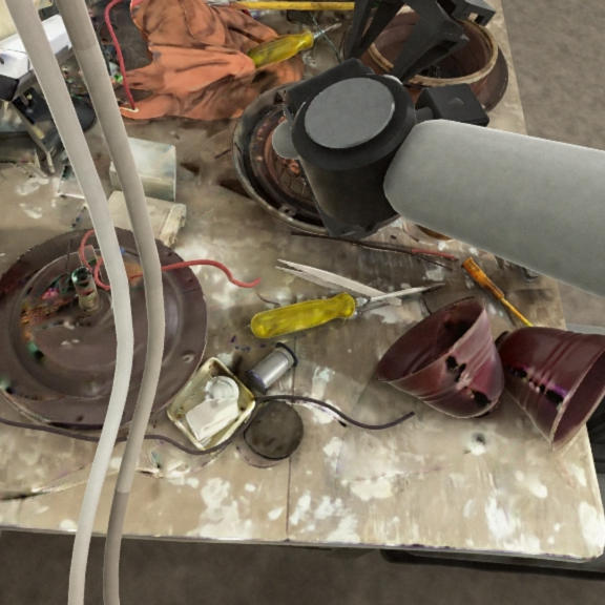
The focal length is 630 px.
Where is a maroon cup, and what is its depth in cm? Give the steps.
Pixel: (575, 366)
Opposite edges: (548, 442), (562, 330)
Size in the image = √((562 − 548)² + (442 − 330)²) = 113 px
Physical size ≈ 9.6 cm
Depth = focal length × physical size / size in the image = 630 × 9.6 / 113 = 53.5 cm
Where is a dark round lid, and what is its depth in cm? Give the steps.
Pixel: (276, 441)
Opposite edges: (261, 457), (290, 405)
Size in the image = √((290 − 261)² + (457 − 405)²) = 60 px
Physical size ≈ 5.3 cm
Depth = focal length × physical size / size in the image = 630 × 5.3 / 60 = 55.6 cm
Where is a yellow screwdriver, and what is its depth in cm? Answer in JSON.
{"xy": [271, 324], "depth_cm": 57.4}
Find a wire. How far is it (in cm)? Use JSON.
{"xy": [19, 424], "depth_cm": 49.3}
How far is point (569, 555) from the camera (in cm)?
52.2
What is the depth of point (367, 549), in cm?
109.5
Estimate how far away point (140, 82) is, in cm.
68.6
